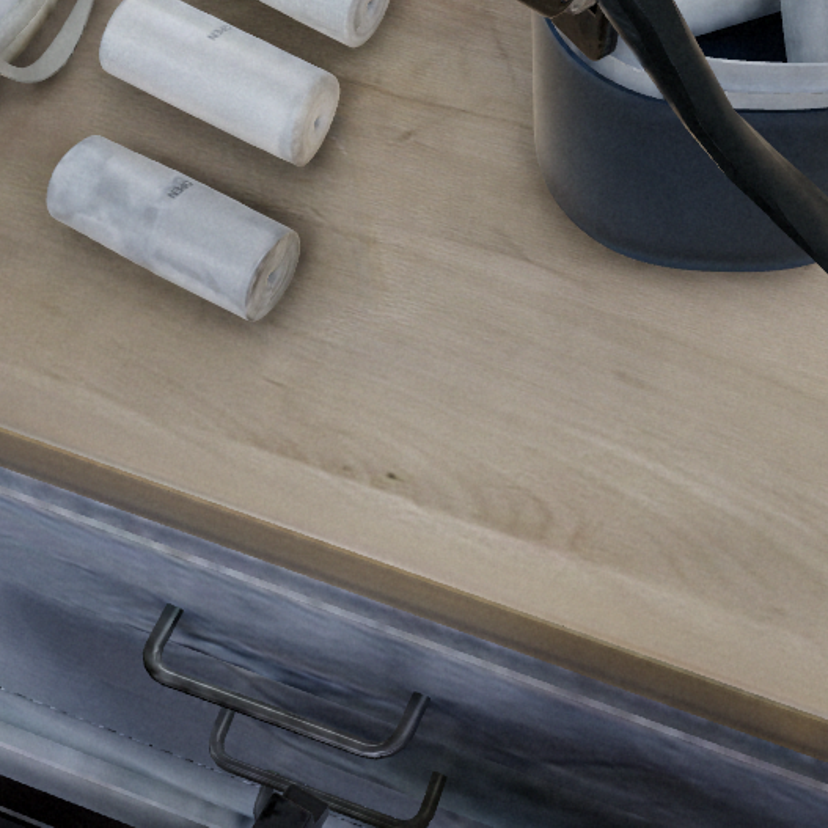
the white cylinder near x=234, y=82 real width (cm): 3
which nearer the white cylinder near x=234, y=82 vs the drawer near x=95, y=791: white cylinder
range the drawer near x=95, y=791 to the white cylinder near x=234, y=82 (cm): 71
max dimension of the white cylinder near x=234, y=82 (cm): 8
